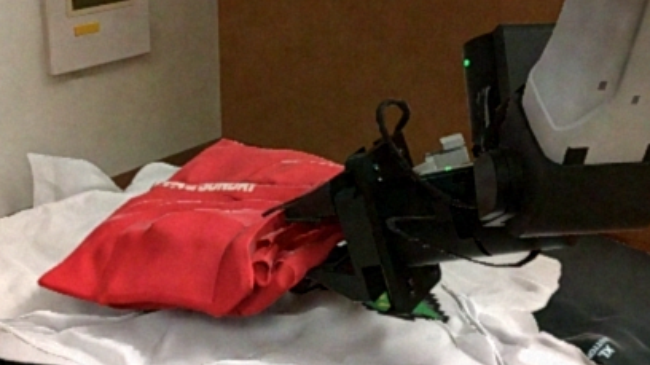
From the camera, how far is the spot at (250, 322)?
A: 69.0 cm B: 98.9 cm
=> A: 69.0 cm
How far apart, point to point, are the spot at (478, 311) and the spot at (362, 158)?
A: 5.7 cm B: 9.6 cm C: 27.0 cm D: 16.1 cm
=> D: 16.1 cm
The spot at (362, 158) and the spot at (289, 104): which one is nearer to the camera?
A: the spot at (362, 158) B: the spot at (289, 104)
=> A: the spot at (362, 158)
